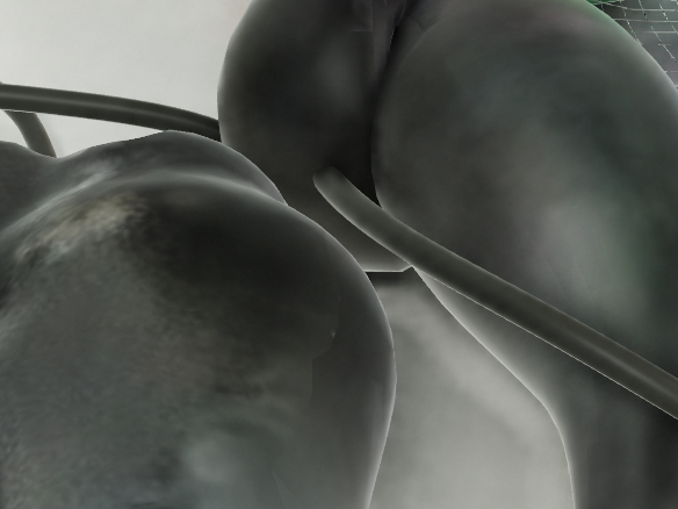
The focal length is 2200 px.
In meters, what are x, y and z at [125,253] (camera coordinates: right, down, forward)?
(-0.022, 0.000, 0.229)

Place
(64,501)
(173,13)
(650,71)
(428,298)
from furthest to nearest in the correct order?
1. (173,13)
2. (428,298)
3. (650,71)
4. (64,501)

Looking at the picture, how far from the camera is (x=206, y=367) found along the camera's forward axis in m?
0.216

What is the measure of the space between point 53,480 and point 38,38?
0.204 metres

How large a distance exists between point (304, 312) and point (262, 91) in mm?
77

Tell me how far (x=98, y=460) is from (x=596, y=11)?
11.5 centimetres

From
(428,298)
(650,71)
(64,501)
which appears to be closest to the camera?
(64,501)

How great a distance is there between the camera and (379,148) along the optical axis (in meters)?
0.289

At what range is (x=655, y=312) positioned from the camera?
0.827 feet

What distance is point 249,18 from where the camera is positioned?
30.7 cm

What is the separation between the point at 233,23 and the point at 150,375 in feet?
0.623

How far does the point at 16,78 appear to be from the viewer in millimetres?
384

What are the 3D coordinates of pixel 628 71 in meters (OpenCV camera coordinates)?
(0.036, -0.023, 0.275)

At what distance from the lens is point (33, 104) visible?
32.2 centimetres

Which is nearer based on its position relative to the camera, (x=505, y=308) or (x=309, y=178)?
(x=505, y=308)

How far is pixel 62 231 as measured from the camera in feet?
0.770

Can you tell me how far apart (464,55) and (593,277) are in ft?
0.130

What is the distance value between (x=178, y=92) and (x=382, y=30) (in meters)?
0.085

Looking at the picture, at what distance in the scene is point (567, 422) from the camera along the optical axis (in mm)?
255

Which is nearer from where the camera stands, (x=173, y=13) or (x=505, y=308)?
(x=505, y=308)

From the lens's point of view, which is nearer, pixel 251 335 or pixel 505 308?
pixel 251 335

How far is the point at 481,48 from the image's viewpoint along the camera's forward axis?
280mm

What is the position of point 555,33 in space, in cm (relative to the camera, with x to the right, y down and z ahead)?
(2.8, -2.8, 27.9)
